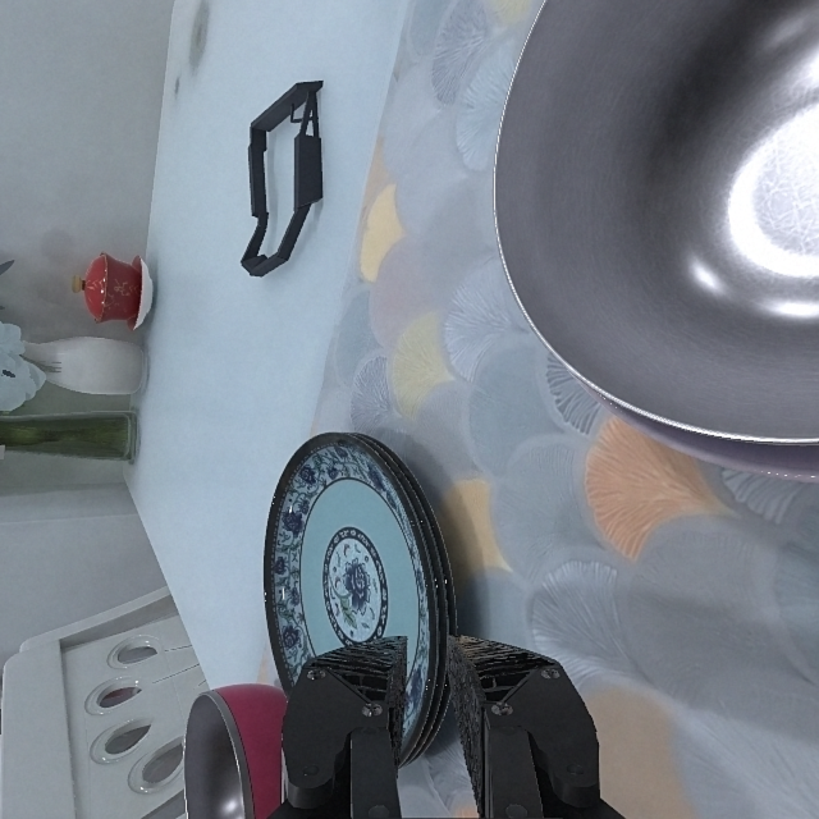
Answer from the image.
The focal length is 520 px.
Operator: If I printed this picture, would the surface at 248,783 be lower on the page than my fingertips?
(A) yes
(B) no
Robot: A
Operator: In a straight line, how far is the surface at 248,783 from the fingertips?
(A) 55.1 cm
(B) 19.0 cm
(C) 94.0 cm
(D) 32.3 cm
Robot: B
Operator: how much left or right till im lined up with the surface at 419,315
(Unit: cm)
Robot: Left 0.1 cm.
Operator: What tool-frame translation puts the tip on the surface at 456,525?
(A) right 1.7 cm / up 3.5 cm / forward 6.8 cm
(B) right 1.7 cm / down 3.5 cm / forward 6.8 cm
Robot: A
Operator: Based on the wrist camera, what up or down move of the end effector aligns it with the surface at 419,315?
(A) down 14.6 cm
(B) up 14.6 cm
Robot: B
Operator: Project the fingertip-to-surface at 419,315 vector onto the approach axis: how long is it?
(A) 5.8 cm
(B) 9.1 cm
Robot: B
